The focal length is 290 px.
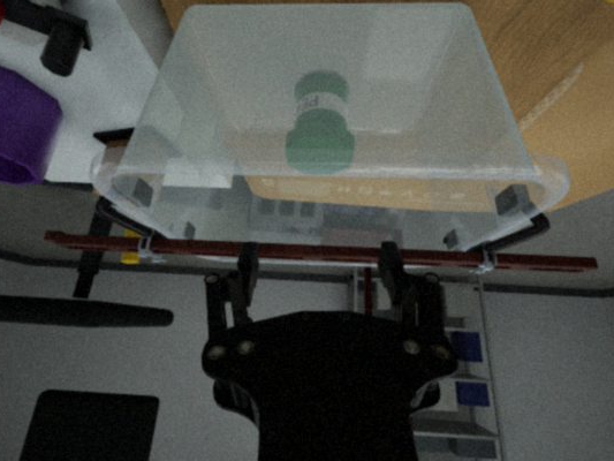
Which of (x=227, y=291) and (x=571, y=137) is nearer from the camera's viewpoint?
(x=227, y=291)

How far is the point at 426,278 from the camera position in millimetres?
139

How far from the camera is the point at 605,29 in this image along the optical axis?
0.22m

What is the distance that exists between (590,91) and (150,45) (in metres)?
0.40

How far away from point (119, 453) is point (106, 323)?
1.757 ft

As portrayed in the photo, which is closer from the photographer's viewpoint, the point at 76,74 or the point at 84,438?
the point at 76,74

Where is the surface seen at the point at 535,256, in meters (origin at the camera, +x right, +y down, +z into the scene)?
(0.162, 0.019, 0.208)

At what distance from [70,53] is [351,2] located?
19.2 centimetres

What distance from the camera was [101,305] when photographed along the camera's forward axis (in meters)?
0.65

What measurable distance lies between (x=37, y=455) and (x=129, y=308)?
625mm

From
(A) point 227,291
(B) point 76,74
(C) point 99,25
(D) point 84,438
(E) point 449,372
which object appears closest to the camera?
(E) point 449,372

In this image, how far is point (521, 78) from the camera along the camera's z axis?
0.26m

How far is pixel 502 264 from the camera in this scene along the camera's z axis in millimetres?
208

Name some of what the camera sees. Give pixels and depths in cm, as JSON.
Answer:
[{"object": "clear plastic basket", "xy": [218, 120], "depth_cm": 16.0}, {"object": "purple bin", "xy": [6, 148], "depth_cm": 24.1}]

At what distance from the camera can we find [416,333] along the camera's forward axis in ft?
0.36

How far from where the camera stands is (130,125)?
31.5cm

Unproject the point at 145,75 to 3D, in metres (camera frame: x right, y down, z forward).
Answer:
(-0.141, -0.135, 0.249)

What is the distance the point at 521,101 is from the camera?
11.35 inches
